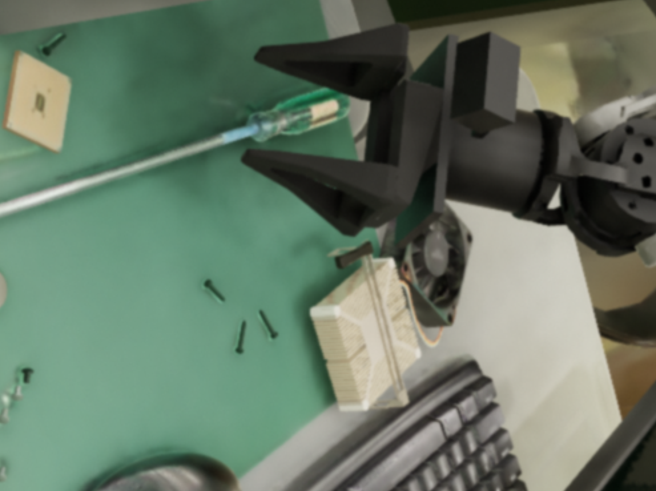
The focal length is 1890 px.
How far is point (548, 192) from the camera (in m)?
1.02
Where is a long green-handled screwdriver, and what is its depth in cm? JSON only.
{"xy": [333, 109], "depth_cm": 114.6}
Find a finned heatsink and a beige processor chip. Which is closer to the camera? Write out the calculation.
Finned heatsink: at (350, 367), depth ≈ 113.4 cm
Beige processor chip: at (29, 92), depth ≈ 94.2 cm
Comparison: 94.2 < 113.4
Closer: beige processor chip
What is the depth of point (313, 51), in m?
1.00
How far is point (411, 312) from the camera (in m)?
1.22
